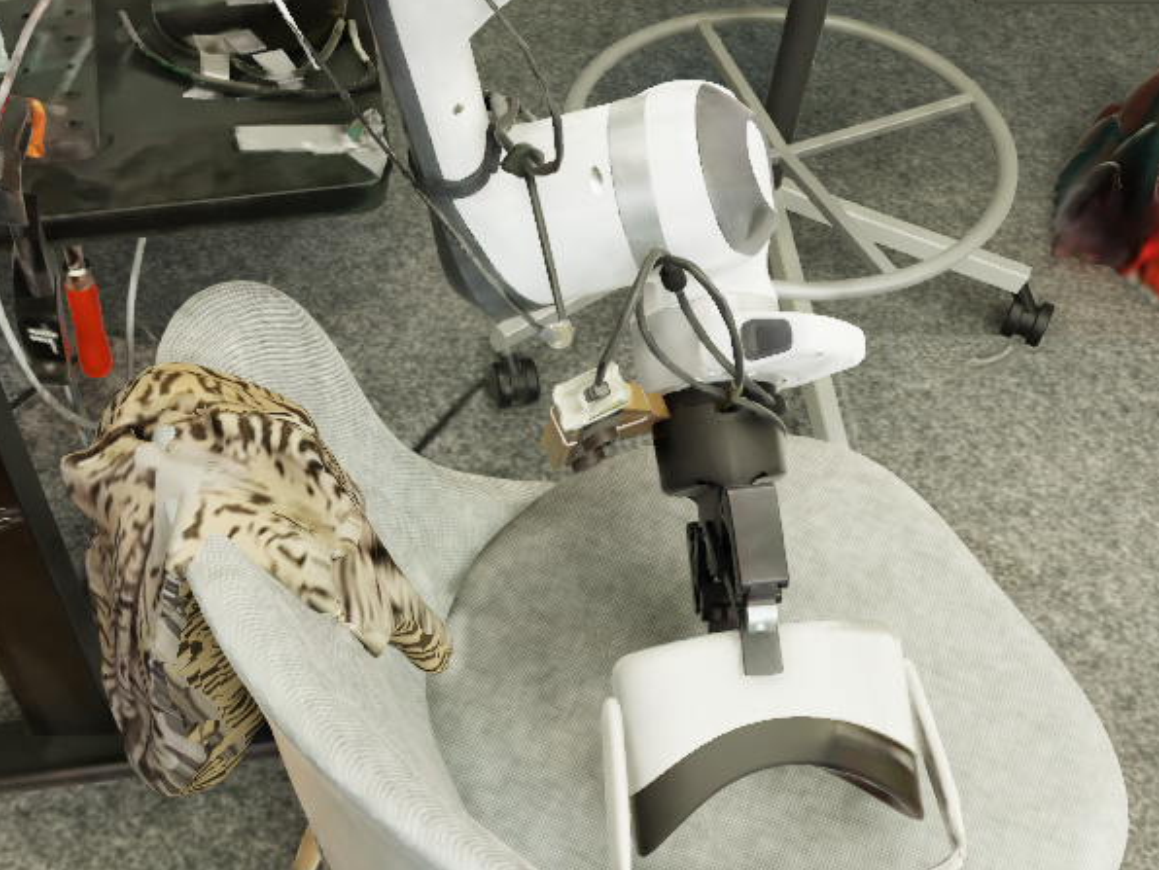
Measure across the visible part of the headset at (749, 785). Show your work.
Actual span: about 19.5 cm
Opposite edges: (606, 806), (946, 757)
Apparent span = sqrt((946 - 606)^2 + (806 - 757)^2) = 344 px
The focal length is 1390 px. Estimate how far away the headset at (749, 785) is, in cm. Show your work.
Distance from the camera = focal length * actual span / apparent span = 1390 * 19.5 / 344 = 78.8 cm
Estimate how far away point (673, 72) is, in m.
2.080
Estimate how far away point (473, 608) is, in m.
0.983
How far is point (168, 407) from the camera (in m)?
0.597
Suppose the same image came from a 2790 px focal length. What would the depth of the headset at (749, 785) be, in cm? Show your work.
Distance from the camera = focal length * actual span / apparent span = 2790 * 19.5 / 344 = 158.2 cm
